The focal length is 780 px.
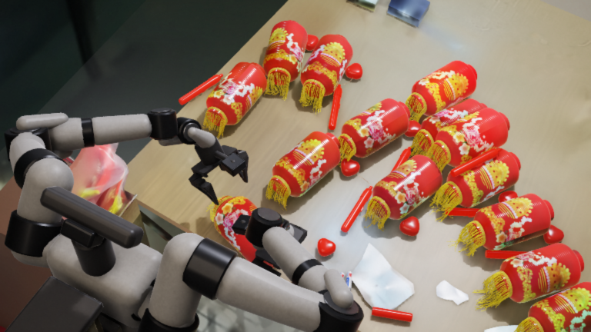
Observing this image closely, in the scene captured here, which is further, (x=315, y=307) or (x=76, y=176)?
(x=76, y=176)

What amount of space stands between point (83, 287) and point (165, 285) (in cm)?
16.5

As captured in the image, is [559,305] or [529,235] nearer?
[559,305]

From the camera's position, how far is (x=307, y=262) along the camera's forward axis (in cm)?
139.4

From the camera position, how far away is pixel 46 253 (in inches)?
54.44

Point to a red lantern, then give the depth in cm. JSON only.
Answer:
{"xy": [524, 274], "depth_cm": 178.2}

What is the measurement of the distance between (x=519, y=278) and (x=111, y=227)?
99.2 centimetres

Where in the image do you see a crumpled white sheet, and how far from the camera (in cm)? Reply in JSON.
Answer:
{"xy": [375, 279], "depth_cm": 187.3}

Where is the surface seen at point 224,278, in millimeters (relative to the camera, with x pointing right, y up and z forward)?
(-115, -181, 1256)

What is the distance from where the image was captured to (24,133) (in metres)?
1.573

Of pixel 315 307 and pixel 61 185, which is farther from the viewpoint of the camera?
pixel 61 185

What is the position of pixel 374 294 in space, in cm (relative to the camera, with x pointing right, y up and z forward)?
(18.7, -30.5, 184.7)

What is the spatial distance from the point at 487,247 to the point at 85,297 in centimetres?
101.9

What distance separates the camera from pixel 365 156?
2.051 m

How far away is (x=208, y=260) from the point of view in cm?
125.7

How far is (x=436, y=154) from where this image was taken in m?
1.974

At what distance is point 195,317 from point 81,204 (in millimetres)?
284

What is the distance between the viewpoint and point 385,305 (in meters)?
1.835

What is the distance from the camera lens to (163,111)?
5.558 feet
